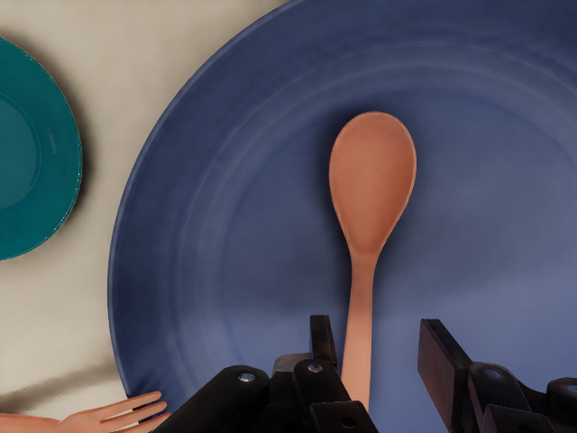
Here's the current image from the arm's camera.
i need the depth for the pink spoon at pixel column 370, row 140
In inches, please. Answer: Approximately 6.8 inches.
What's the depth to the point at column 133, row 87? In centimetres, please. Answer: Around 19.0 centimetres.
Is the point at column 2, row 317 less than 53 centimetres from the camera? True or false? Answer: true
